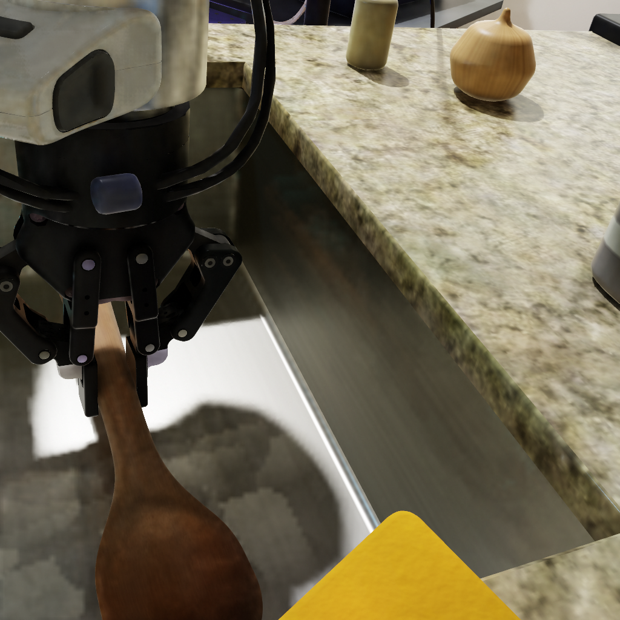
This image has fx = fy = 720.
Input: What's the additional depth of the point at (518, 190) compared with the point at (442, 577)? Give it in m.
Output: 0.226
Input: How far away from the viewer does the onion at pixel (491, 55) sit? Give it in m.
Output: 0.463
Input: How long would a straight line from the olive-beige container at pixel (381, 19) to the onion at pixel (491, 55) be? Give it in m.
Output: 0.080
Input: What's the distance to the olive-beige container at pixel (381, 19) from the camera position? Give it in m.
Output: 0.486
Input: How far is the point at (230, 342) from where the picture was taken? Give it in m.
Output: 0.493
